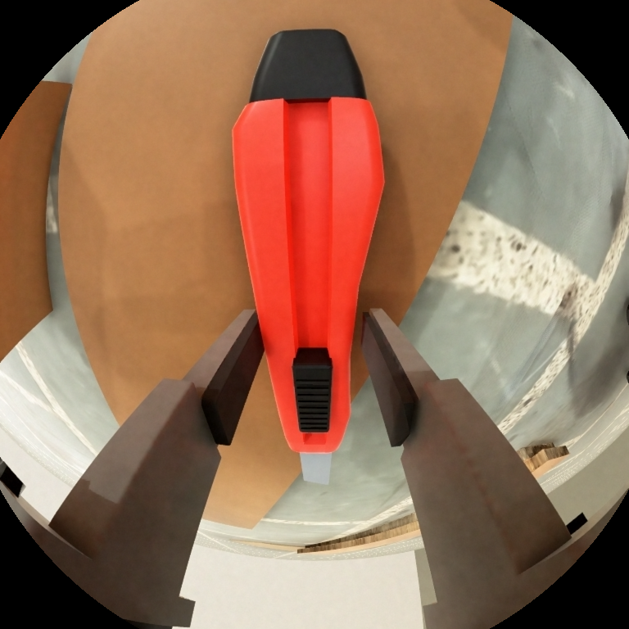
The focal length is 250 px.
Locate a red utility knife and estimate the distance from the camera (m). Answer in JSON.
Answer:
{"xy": [328, 185], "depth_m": 0.053}

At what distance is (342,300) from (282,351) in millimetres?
24

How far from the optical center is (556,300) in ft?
0.415

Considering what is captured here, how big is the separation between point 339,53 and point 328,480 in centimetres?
21.1

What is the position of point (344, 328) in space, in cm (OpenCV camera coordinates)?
(0.8, 0.4, 6.8)

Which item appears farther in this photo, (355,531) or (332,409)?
(355,531)

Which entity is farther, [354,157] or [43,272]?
[43,272]

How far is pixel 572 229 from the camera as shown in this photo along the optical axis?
9.7 cm

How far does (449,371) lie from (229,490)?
0.277 m

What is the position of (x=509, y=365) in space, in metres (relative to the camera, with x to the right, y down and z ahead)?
(0.164, 0.043, 0.161)

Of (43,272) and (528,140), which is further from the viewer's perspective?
(43,272)

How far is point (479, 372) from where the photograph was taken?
162mm

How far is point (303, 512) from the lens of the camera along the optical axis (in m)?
0.377

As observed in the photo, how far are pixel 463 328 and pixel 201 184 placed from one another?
0.160 meters

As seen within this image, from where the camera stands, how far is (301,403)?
0.260 ft

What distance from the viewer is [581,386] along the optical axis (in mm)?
202

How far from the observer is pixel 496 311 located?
13.2 centimetres

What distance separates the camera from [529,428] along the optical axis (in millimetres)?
240
